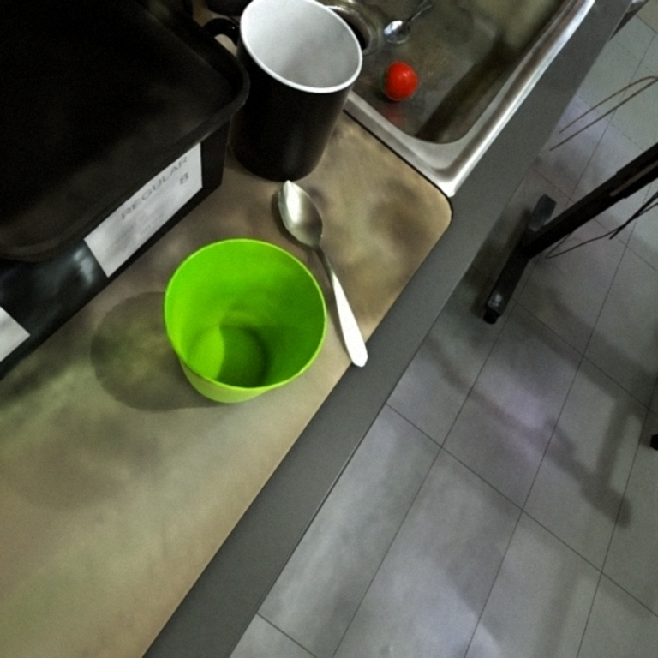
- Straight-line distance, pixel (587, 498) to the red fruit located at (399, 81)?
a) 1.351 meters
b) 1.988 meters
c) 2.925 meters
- a)
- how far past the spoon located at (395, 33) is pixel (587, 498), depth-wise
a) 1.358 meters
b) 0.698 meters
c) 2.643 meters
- b)
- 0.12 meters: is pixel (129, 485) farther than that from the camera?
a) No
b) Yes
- b)
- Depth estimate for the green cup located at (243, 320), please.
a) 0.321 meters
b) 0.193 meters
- a)
